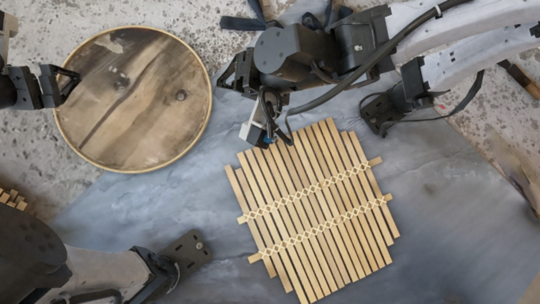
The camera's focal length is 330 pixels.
### Looking at this photo, is point (22, 219) or the black cloth ties at (257, 23) farther from where the picture was taken?
black cloth ties at (257, 23)

### How much is the distance from the tan bamboo slat mat at (280, 270) to the black cloth ties at (257, 23) (millimeters)? Leave out the unit.
524

### From the camera, how far is the tan bamboo slat mat at (280, 270) (millimeters)? Leave out the unit.
650

### Is the camera closer to point (314, 50) than to point (11, 232)? True or false?
false

